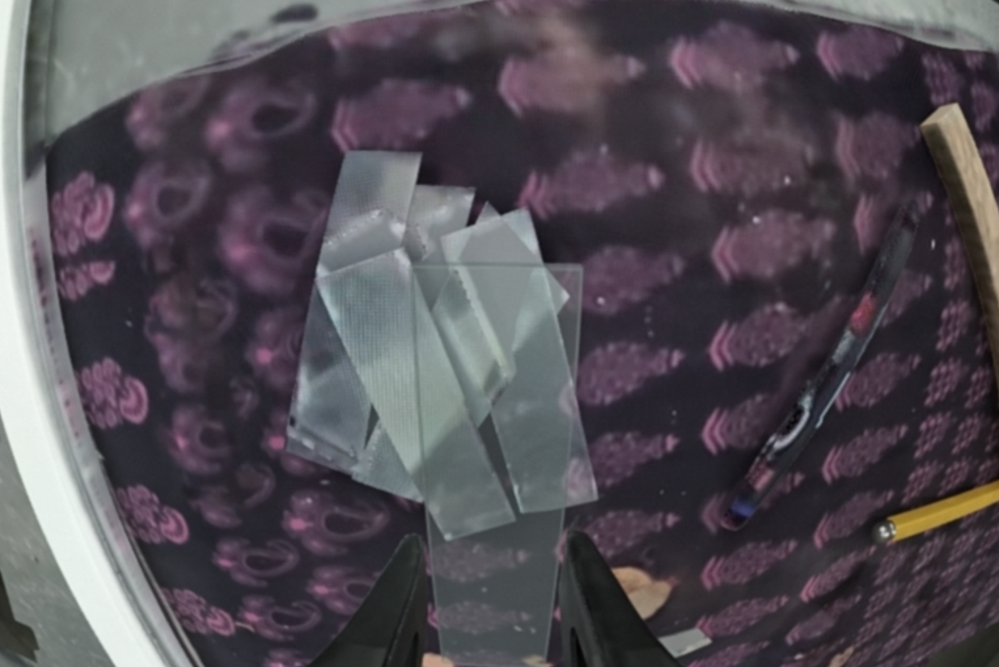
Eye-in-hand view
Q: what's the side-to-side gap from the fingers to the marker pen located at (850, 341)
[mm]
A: right 121 millimeters
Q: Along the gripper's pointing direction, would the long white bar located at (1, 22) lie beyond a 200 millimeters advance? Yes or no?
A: no
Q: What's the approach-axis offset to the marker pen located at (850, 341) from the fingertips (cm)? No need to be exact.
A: 6 centimeters
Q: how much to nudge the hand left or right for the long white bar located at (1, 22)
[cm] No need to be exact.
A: left 24 centimeters
